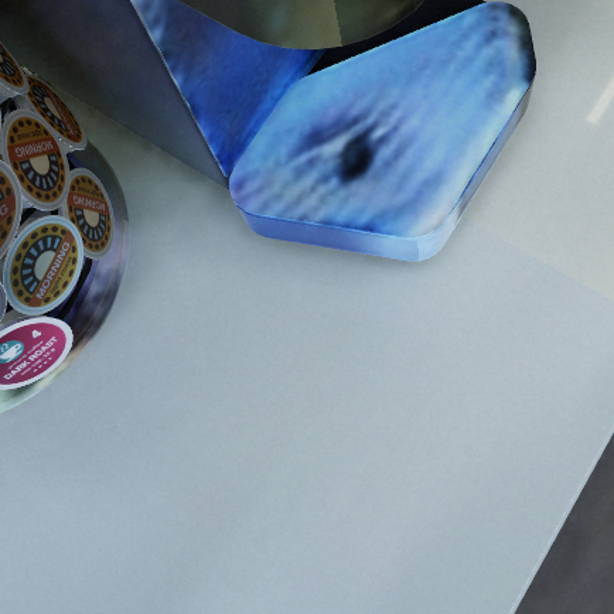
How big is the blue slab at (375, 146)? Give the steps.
Physical size ≈ 16.4 cm
Edge pixels: (314, 246), (457, 14)
Size in the image = √((457 − 314)² + (246 − 14)²) = 273 px
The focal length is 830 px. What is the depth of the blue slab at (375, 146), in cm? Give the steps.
Distance from the camera = focal length × physical size / size in the image = 830 × 16.4 / 273 = 49.9 cm
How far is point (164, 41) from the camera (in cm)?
36.3
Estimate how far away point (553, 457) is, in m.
0.442
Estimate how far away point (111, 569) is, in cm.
43.8
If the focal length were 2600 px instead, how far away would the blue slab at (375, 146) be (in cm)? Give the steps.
Distance from the camera = focal length × physical size / size in the image = 2600 × 16.4 / 273 = 156.2 cm
